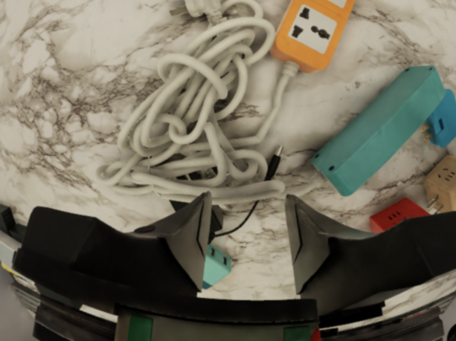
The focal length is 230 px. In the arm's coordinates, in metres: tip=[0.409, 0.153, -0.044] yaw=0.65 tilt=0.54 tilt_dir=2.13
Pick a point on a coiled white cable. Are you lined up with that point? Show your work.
Coiled white cable: pixel (209, 85)
Going straight down, the gripper lands at: (248, 174)
Error right in the picture ≈ -0.030 m
Error up in the picture ≈ 0.067 m
Picture right, in the arm's axes = (cos(yaw), sin(yaw)) = (cos(0.65), sin(0.65)) = (0.796, 0.605)
Picture up, in the arm's axes = (-sin(yaw), cos(yaw)) = (-0.605, 0.796)
Move = error right · picture right + error up · picture up = -0.030 · (0.796, 0.605) + 0.067 · (-0.605, 0.796) = (-0.064, 0.035) m
Goal = tip + move = (0.409, 0.153) + (-0.064, 0.035) = (0.345, 0.188) m
Distance to move = √((-0.064)² + 0.035²) = 0.073 m
Lined up (within 0.02 m)? 0.073 ≥ 0.02, so no
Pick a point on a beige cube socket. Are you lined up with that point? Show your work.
Beige cube socket: pixel (441, 183)
Going straight down, the gripper lands at: (248, 174)
Error right in the picture ≈ 0.232 m
Error up in the picture ≈ -0.025 m
Picture right, in the arm's axes = (cos(yaw), sin(yaw)) = (cos(0.65), sin(0.65)) = (0.796, 0.605)
Picture up, in the arm's axes = (-sin(yaw), cos(yaw)) = (-0.605, 0.796)
Move = error right · picture right + error up · picture up = 0.232 · (0.796, 0.605) + (-0.025) · (-0.605, 0.796) = (0.200, 0.120) m
Goal = tip + move = (0.409, 0.153) + (0.200, 0.120) = (0.609, 0.273) m
Distance to move = √(0.200² + 0.120²) = 0.233 m
Lined up (within 0.02 m)? 0.233 ≥ 0.02, so no
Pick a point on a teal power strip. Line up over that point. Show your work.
Teal power strip: pixel (408, 108)
Going straight down, the gripper lands at: (248, 174)
Error right in the picture ≈ 0.139 m
Error up in the picture ≈ 0.056 m
Picture right, in the arm's axes = (cos(yaw), sin(yaw)) = (cos(0.65), sin(0.65)) = (0.796, 0.605)
Picture up, in the arm's axes = (-sin(yaw), cos(yaw)) = (-0.605, 0.796)
Move = error right · picture right + error up · picture up = 0.139 · (0.796, 0.605) + 0.056 · (-0.605, 0.796) = (0.077, 0.129) m
Goal = tip + move = (0.409, 0.153) + (0.077, 0.129) = (0.486, 0.282) m
Distance to move = √(0.077² + 0.129²) = 0.150 m
Lined up before the move (within 0.02 m)? 0.150 ≥ 0.02, so no
